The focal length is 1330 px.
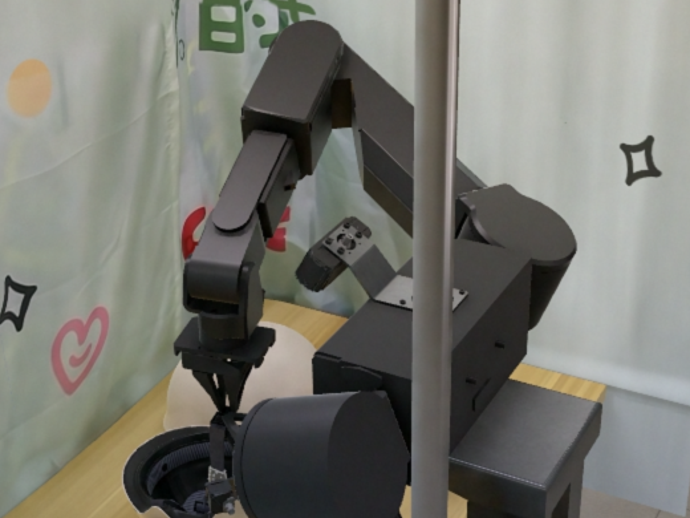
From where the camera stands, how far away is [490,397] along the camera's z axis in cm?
132.0

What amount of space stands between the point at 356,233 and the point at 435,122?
0.642 meters

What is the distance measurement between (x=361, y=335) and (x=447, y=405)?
47.3 centimetres

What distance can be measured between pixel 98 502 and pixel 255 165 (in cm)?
53.8

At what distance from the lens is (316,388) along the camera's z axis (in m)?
1.212

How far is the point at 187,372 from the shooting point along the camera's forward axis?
70.86 inches

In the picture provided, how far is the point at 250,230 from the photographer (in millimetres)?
1449

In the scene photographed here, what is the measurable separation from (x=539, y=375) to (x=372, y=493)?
90.5cm

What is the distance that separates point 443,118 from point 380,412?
0.527 m

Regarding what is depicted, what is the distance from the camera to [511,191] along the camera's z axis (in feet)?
4.796

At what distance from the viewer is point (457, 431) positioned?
125.2 cm

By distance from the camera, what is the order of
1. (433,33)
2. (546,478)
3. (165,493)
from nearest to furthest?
(433,33) < (546,478) < (165,493)

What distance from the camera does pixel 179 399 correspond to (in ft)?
5.911

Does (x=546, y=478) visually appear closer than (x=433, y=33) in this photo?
No

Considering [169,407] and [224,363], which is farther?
[169,407]

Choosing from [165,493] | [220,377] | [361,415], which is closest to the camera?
[361,415]

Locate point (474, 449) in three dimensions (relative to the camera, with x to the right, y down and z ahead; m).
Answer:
(0.122, 0.179, 1.256)

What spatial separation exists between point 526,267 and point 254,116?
0.384 meters

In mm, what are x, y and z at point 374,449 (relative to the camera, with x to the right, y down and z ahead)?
(25, 162, 1132)

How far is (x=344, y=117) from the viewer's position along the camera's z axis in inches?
63.99

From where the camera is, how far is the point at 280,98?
1.526m

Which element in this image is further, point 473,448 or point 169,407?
point 169,407

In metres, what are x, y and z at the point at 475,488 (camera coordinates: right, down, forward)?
(0.122, 0.213, 1.242)
